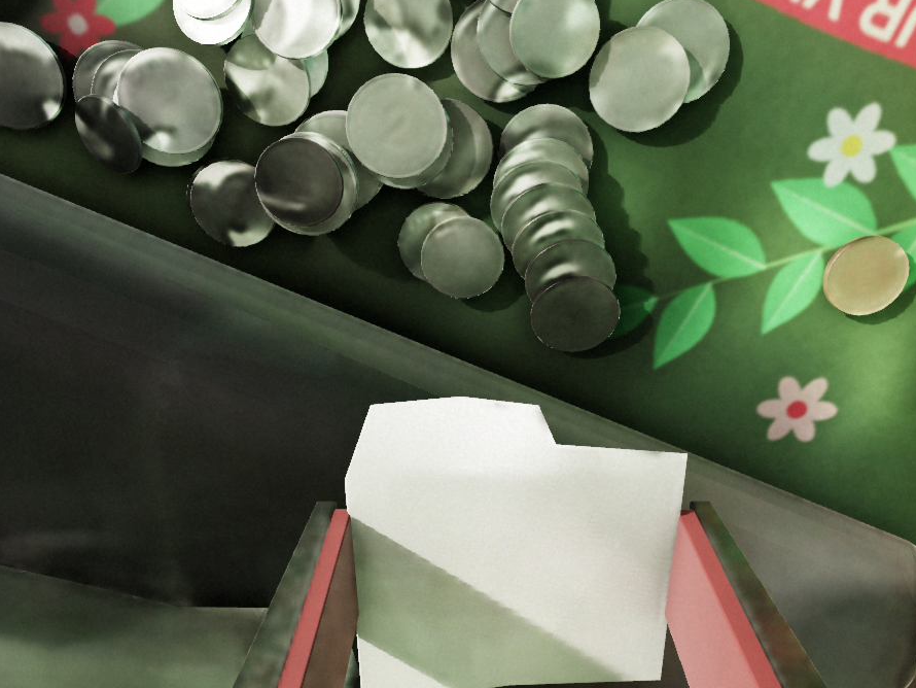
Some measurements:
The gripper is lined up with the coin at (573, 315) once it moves 2.1 cm right and 2.0 cm up.
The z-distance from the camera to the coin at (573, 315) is 18.4 cm.
